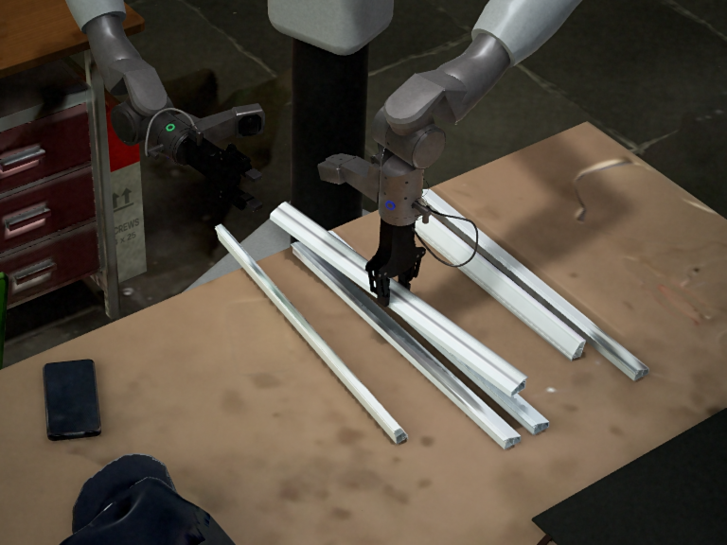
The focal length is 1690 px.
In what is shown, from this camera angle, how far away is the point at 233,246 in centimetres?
249.4

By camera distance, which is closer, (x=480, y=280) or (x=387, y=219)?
(x=387, y=219)

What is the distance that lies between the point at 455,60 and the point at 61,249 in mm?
1329

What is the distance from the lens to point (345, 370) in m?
2.296

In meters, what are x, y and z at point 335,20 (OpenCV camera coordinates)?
(-0.044, -0.400, 2.688)

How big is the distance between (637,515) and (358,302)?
522 millimetres

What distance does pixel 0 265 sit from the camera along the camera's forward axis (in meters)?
3.238

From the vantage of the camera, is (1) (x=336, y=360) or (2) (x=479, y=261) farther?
(2) (x=479, y=261)

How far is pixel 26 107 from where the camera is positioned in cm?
307.8

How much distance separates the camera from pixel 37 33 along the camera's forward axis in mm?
3030

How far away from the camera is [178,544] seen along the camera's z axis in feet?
6.574

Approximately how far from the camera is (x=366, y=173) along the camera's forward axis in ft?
7.475

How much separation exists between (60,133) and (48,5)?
23.7 centimetres

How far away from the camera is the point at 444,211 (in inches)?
102.06

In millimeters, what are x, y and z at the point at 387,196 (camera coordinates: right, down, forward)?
(32, -100, 2224)

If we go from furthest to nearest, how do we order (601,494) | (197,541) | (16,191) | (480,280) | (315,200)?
(16,191), (315,200), (480,280), (601,494), (197,541)

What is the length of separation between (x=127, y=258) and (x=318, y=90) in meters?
0.912
